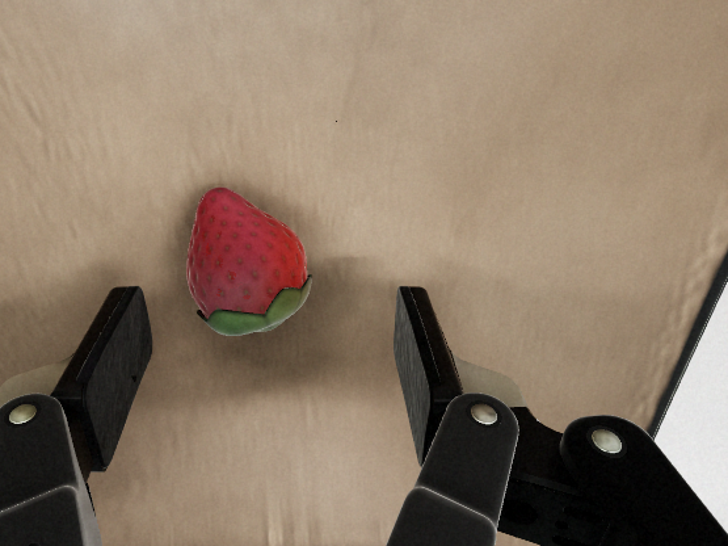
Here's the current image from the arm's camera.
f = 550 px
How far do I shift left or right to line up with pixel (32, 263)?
For pixel (32, 263): 64 mm to the left.
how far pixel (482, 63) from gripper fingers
Distance is 77 mm.
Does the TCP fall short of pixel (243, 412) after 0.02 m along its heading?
no
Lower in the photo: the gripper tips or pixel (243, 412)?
Pixel (243, 412) is lower in the photo.
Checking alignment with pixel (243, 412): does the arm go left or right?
Left for pixel (243, 412).
